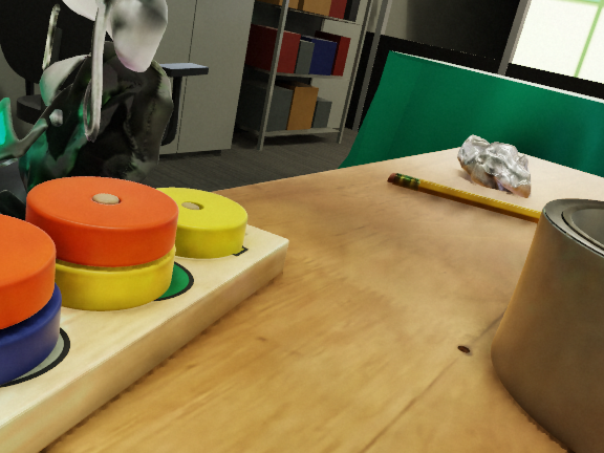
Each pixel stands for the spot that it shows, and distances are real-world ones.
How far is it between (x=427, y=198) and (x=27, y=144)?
13.06 inches

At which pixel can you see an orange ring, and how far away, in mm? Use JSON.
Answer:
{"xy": [142, 237], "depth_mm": 134}

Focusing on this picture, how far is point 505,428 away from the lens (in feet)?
0.48

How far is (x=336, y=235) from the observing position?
0.828 ft

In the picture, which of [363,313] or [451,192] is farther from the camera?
[451,192]

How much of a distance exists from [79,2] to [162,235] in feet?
1.38

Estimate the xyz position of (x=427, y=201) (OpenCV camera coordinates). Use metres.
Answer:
(0.073, -0.014, 0.335)

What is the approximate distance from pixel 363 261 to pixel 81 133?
373 mm

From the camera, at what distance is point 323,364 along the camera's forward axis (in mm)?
157

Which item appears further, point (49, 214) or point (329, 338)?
point (329, 338)

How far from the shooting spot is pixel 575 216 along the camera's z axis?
17.5cm

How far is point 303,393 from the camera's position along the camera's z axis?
143 mm

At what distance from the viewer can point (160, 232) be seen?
0.14 meters

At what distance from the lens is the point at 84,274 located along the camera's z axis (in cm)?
13.0

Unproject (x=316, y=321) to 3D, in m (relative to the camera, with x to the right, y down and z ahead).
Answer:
(0.004, 0.029, 0.178)

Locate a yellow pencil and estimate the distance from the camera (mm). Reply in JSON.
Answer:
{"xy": [419, 184], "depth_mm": 348}

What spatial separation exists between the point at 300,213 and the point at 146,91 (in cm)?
29.0

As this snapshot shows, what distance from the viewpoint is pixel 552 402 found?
146 mm

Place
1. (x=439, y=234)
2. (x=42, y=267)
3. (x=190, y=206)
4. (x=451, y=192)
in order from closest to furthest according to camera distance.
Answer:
(x=42, y=267), (x=190, y=206), (x=439, y=234), (x=451, y=192)

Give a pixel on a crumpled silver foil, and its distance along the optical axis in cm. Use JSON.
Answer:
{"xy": [515, 173], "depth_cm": 39.4}
